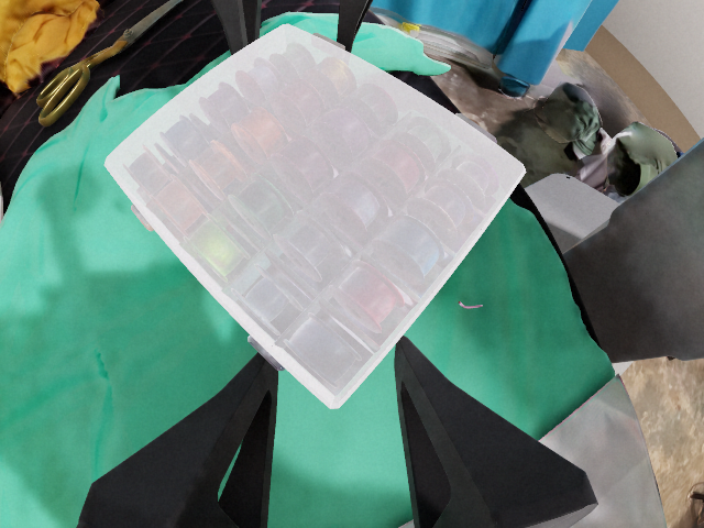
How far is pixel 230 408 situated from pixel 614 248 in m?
0.378

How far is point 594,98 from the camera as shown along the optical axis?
1297 mm

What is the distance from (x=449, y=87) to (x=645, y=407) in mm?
1451

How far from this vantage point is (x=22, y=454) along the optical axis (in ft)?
0.460

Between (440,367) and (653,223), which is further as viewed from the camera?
(653,223)

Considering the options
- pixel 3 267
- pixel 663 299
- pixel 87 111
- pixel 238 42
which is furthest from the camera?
pixel 663 299

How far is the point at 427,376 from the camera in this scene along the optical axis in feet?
0.265

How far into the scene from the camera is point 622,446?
0.512 ft

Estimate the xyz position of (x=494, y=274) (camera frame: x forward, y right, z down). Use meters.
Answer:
(0.195, 0.084, 0.006)

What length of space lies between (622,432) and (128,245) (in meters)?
0.337

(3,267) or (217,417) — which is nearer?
(217,417)

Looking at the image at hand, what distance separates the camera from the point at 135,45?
0.262m

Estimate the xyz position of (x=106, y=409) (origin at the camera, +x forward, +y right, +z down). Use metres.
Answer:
(0.162, -0.149, 0.088)

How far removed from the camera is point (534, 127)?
3.921 feet

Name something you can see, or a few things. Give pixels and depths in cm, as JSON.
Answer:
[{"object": "translucent plastic organizer box", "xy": [351, 240], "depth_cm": 9.4}, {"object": "mustard yellow crumpled cloth", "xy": [39, 59], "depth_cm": 22.6}, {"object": "gold-handled scissors", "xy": [51, 100], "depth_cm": 23.0}]

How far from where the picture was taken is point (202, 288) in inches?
7.37

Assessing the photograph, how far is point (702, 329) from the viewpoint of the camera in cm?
20.6

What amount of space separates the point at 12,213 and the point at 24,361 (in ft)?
0.388
